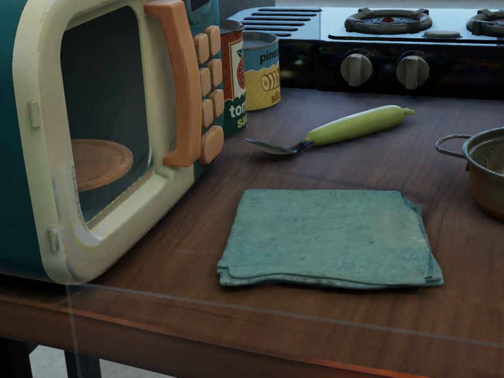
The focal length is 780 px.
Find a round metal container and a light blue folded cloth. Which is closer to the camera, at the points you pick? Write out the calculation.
Round metal container: at (489, 163), depth ≈ 50.0 cm
Light blue folded cloth: at (326, 238), depth ≈ 42.7 cm
Depths: 42.7 < 50.0
Answer: light blue folded cloth
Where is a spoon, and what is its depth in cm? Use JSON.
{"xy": [359, 126], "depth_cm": 58.1}
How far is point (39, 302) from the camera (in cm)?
39.8
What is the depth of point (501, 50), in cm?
63.9
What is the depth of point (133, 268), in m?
0.42
